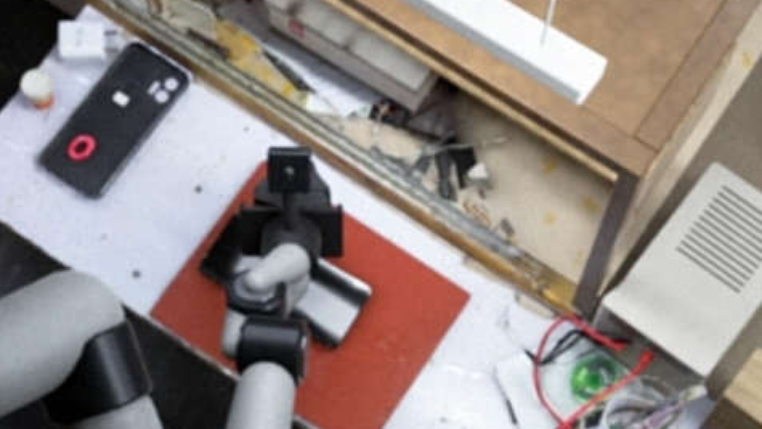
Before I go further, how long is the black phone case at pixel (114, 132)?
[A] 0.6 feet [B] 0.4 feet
A
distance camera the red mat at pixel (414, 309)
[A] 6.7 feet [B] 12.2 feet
A
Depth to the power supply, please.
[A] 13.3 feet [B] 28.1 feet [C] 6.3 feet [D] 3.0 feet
C
